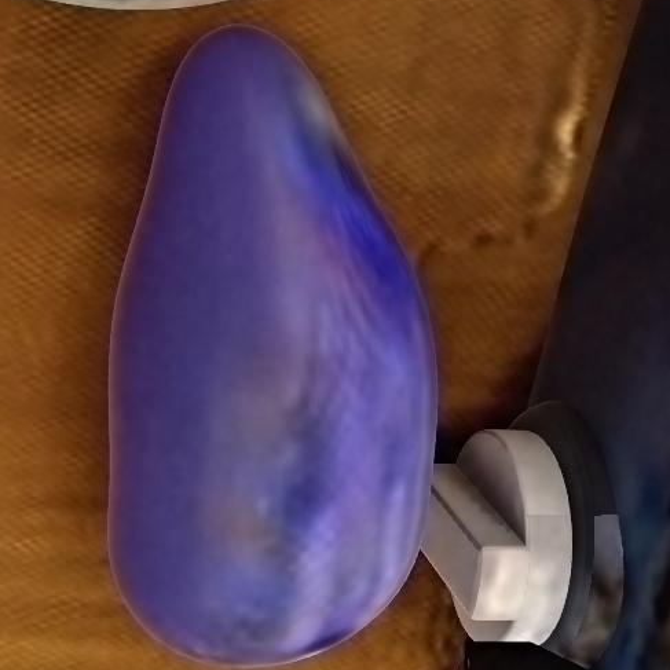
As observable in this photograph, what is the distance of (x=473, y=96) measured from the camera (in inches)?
8.00

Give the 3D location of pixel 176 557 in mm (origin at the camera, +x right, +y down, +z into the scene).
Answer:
(-18, 25, 182)

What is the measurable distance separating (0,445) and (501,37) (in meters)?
0.08

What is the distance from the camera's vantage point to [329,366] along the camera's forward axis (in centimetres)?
17.3

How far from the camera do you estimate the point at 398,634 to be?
0.783 ft

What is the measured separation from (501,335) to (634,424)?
2.9 cm

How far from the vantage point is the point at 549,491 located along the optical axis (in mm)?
202

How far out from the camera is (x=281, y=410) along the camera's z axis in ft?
0.57

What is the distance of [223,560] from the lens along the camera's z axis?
180 mm

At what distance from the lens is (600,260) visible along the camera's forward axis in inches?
8.13

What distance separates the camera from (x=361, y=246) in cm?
17.6

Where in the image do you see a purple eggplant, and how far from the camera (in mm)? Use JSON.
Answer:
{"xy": [240, 530], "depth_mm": 178}

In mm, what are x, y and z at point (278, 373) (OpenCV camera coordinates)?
(-6, 4, 172)
